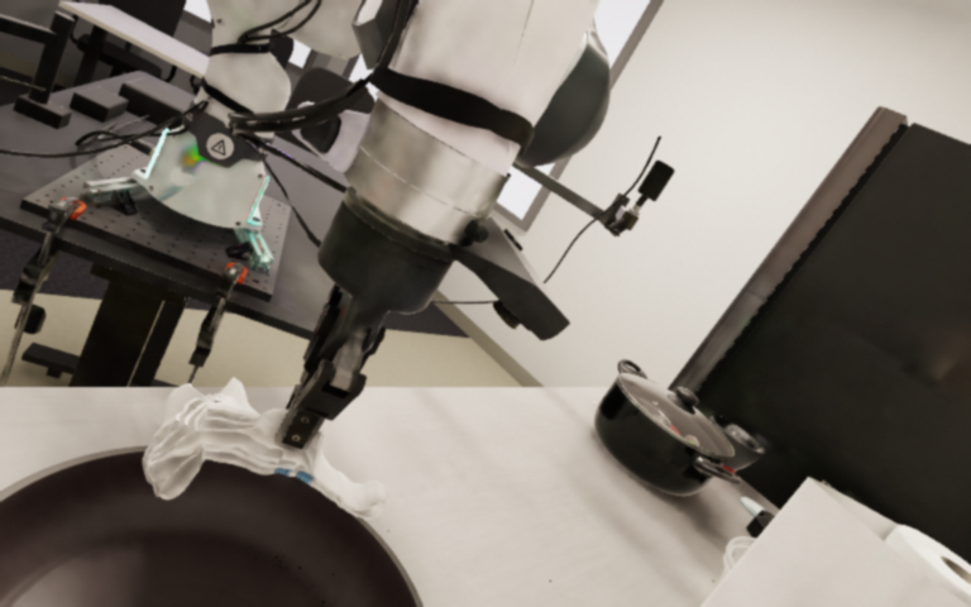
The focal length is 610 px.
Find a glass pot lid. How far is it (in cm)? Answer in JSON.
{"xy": [661, 409], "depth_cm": 107.0}
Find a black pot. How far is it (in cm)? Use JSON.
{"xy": [621, 416], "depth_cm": 107.8}
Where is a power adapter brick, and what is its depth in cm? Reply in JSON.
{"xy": [110, 104], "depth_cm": 115.6}
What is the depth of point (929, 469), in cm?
123.8
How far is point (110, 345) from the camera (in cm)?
86.0
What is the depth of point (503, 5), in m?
0.288
